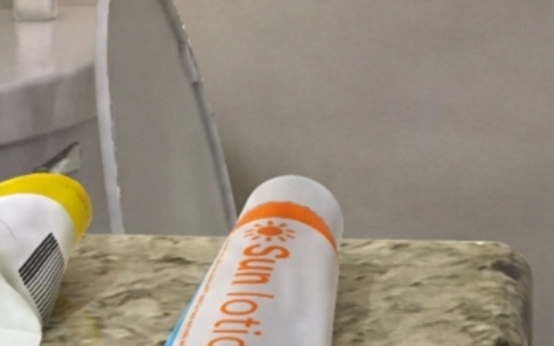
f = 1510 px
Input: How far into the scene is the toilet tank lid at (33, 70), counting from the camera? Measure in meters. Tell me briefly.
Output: About 1.13 metres.
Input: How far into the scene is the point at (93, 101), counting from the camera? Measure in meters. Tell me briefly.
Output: About 1.17 metres.
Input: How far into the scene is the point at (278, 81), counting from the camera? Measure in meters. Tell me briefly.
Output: About 1.70 metres.
